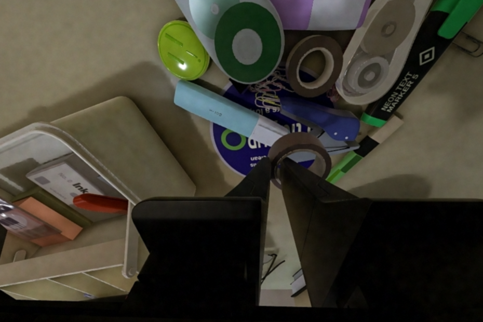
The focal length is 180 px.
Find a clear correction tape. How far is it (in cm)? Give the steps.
Location: (370, 78)
Edge pixels: (363, 22), (411, 46)
Apparent size = √((411 - 363)² + (46 - 22)²) = 54 px
Real size ≈ 3.7 cm
Distance = focal length · real size / apparent size = 180 · 3.7 / 54 = 12.3 cm
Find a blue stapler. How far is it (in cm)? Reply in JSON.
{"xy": [327, 127], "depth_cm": 15.7}
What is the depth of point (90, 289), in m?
0.18
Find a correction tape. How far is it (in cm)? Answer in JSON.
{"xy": [236, 28], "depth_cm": 10.7}
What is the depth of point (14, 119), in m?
0.18
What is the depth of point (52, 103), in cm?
17.2
